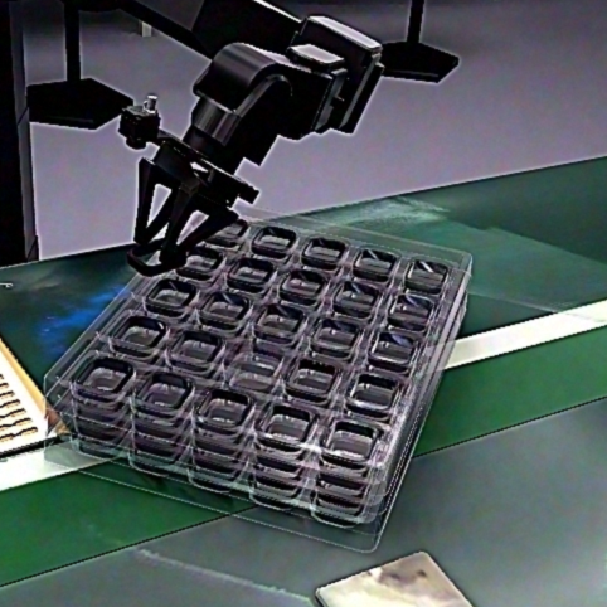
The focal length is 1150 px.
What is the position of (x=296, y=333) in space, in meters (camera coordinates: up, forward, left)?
(-0.028, 1.071, 0.006)

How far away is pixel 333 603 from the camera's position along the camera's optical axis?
0.88m

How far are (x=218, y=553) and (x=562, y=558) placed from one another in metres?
0.28

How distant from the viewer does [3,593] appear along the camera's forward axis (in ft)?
2.85

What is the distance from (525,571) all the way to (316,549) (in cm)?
17.1

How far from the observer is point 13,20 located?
1.59 metres

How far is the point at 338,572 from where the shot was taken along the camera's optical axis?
916 millimetres

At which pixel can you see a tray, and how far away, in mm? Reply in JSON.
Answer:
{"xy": [302, 528], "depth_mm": 945}

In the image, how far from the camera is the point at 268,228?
1229 millimetres

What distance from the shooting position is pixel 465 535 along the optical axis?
96.2 cm

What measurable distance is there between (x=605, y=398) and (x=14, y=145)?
95.3 centimetres

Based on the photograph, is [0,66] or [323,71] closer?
[323,71]

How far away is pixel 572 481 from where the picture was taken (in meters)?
1.03

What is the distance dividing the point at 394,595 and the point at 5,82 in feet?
3.40

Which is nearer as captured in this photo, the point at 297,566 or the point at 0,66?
the point at 297,566

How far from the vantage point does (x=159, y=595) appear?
88.1cm

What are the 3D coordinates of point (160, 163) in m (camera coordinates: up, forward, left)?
(0.128, 1.041, 0.130)
